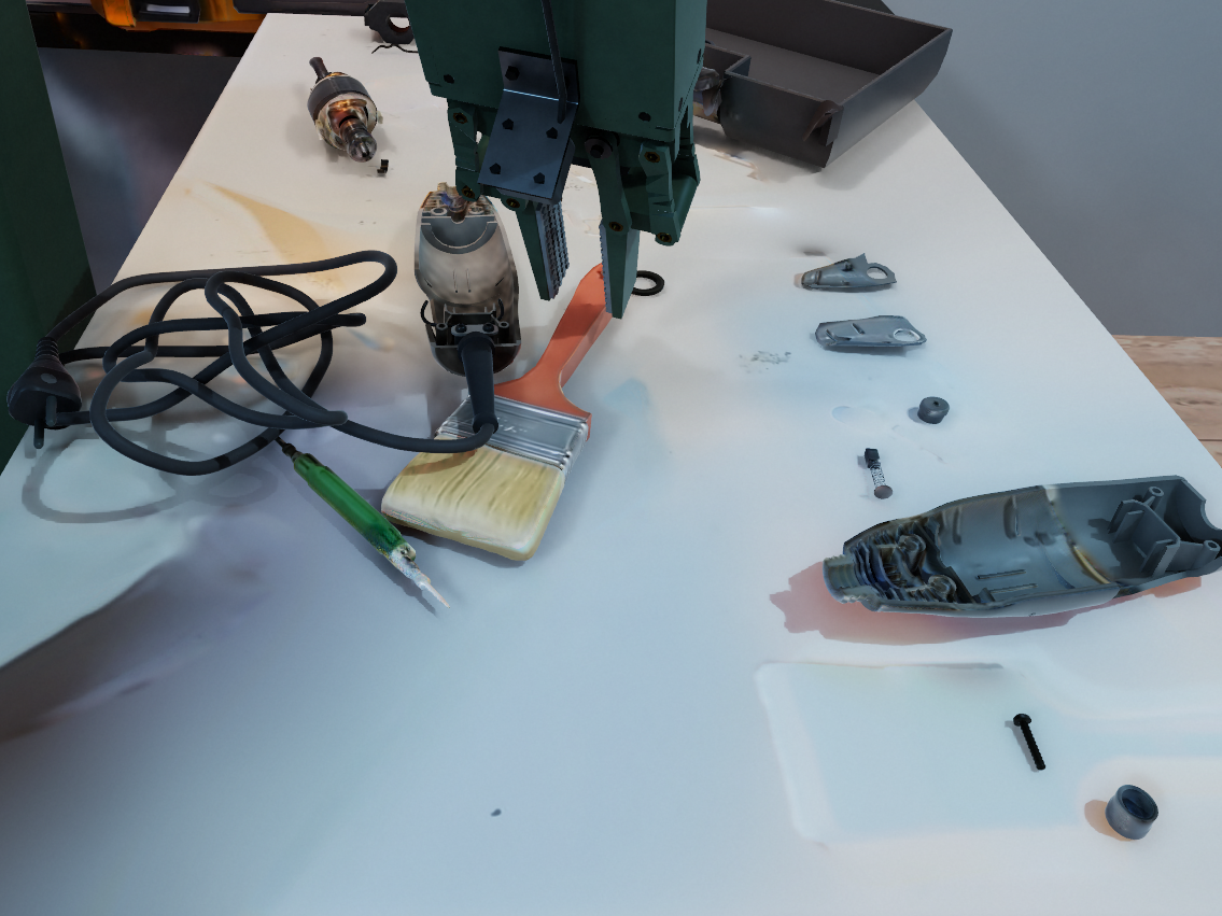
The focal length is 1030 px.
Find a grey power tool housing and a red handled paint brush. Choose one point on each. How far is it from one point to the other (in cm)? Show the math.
Grey power tool housing: at (488, 318), depth ~ 47.9 cm
Red handled paint brush: at (510, 492), depth ~ 39.2 cm
Offset in the image plane ~ 7.0 cm
Depth offset = 47.9 - 39.2 = 8.7 cm
Distance = sqrt(offset in the image plane**2 + depth offset**2) = sqrt(7.0**2 + 8.7**2) = 11.2 cm
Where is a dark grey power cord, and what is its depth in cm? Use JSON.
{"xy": [54, 392], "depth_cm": 42.1}
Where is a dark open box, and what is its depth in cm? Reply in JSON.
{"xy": [824, 48], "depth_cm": 81.9}
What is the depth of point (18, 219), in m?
0.837
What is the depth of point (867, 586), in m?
0.353
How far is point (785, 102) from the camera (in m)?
0.647
